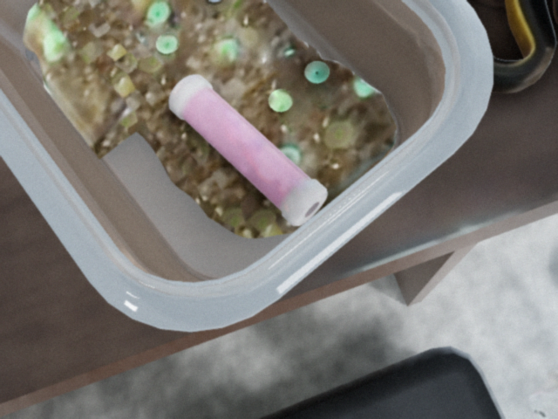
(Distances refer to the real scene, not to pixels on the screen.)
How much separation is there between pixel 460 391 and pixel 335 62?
1.884 feet

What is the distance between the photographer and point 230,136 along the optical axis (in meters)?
0.167

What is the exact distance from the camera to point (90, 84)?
192 millimetres

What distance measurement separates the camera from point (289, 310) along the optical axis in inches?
7.73

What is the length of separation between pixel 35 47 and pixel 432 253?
152 mm

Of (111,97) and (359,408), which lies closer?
(111,97)

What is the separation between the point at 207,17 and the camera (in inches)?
7.73

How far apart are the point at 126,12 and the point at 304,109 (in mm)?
73

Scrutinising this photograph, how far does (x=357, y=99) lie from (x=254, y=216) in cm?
5.0

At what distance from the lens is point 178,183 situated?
0.589 feet

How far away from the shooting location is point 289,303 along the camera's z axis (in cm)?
18.4

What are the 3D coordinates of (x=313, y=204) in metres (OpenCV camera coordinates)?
(0.010, -0.001, 0.162)

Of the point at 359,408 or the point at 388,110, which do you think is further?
the point at 359,408

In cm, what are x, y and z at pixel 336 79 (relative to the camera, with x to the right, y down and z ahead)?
(1.9, -4.1, 18.5)

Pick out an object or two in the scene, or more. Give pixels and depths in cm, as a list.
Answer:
- small pink thread spool (206, 109): 17.0 cm

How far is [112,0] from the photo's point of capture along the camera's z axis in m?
0.202

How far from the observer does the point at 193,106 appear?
6.76 inches
